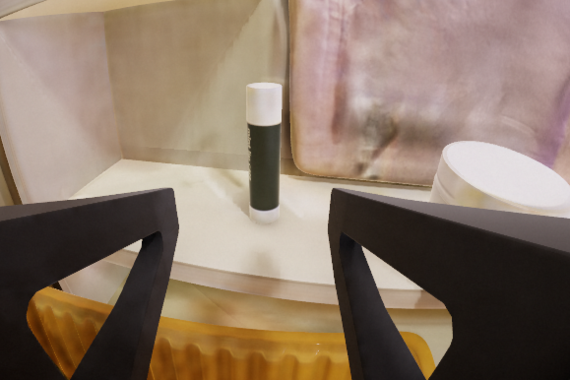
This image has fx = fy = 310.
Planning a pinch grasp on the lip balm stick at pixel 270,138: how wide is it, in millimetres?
15 mm
